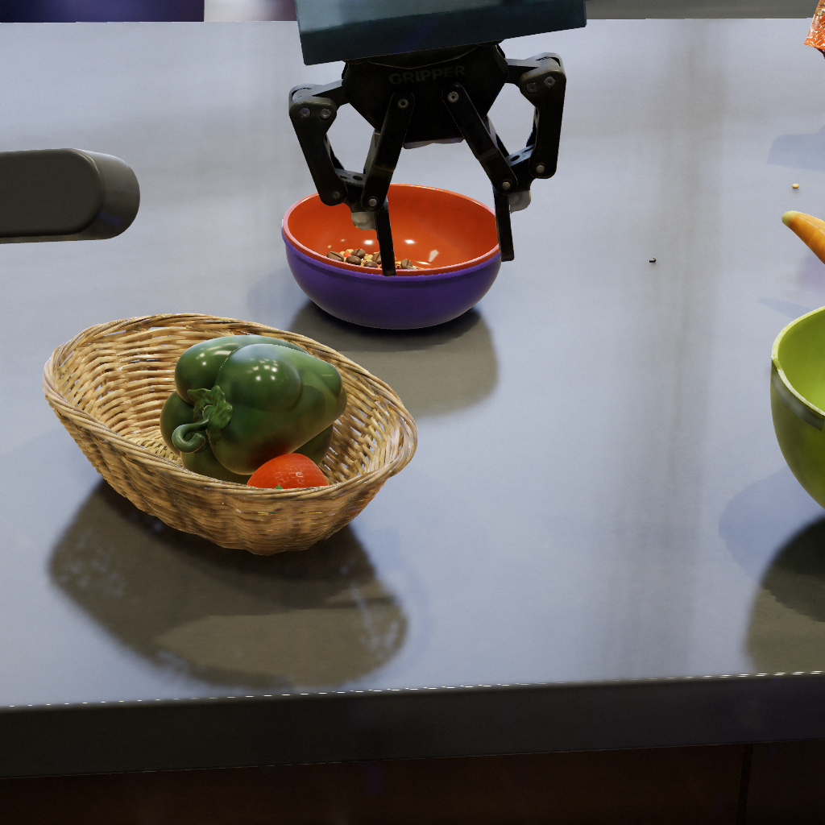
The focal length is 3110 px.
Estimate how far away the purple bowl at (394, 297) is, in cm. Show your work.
True span ≈ 11.6 cm
Edge pixels: (291, 273), (485, 295)
Span in the image = √((485 − 291)² + (295 − 273)²) = 195 px
Depth = focal length × true span / span in the image = 3110 × 11.6 / 195 = 185.0 cm
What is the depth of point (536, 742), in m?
1.515
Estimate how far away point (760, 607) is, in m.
1.579
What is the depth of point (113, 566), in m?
1.586
